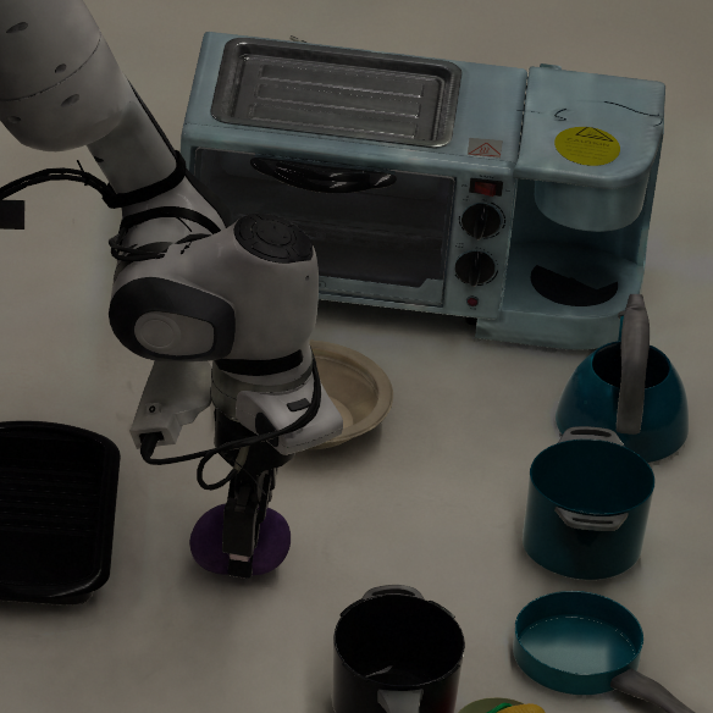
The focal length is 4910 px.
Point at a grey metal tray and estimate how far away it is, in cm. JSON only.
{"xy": [332, 99], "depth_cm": 468.9}
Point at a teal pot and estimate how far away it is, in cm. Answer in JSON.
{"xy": [596, 495], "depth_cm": 450.7}
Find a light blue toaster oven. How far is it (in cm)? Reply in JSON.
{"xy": [563, 239], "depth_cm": 477.8}
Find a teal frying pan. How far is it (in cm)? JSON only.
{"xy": [563, 659], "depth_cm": 434.8}
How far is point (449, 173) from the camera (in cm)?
460.7
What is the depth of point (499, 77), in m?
4.720
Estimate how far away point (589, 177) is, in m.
4.589
